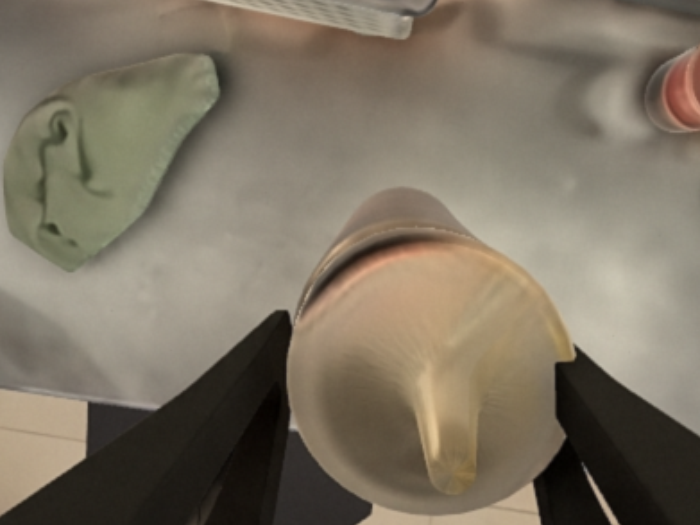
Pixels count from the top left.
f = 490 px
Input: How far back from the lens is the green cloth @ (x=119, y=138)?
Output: The camera is 319 millimetres from the green cloth @ (x=119, y=138).
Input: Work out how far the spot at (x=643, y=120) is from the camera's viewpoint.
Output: It's 306 millimetres away.
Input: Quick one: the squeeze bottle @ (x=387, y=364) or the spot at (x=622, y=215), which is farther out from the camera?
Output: Farther: the spot at (x=622, y=215)
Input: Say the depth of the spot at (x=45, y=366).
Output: I'd say 396 millimetres.
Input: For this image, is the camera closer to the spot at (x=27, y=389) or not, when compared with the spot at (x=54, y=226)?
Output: No
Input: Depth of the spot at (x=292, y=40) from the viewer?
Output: It's about 324 millimetres away.
